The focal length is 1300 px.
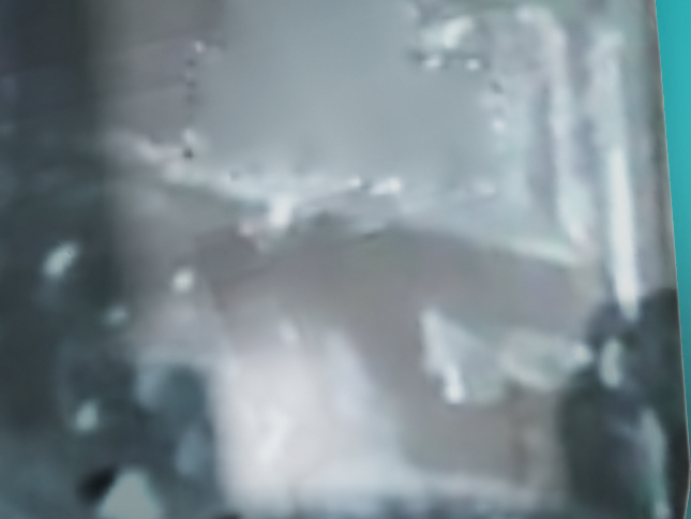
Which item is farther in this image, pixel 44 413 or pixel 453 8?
pixel 453 8

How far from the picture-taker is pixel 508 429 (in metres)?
0.12

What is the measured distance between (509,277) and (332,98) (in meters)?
0.03

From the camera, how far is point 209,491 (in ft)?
0.38

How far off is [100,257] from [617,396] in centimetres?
5.1

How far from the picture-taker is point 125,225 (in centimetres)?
12.3

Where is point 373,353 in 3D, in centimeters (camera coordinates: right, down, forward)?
(0.3, 0.9, 12.3)

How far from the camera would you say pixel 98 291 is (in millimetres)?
120

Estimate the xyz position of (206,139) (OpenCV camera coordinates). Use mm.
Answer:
(-14, -12, 127)

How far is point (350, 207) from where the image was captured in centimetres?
12.7

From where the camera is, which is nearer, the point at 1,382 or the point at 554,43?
the point at 1,382

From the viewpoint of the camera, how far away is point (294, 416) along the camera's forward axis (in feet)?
0.39

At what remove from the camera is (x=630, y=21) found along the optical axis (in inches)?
5.46

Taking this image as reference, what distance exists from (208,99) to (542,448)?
4.7cm

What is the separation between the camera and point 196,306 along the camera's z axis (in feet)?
0.40

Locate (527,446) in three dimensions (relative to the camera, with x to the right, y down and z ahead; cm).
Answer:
(1.7, 1.7, 12.2)

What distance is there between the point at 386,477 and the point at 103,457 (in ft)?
0.09

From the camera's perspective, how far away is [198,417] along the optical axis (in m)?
0.12

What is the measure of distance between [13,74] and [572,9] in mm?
58

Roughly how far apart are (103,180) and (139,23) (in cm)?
1.7
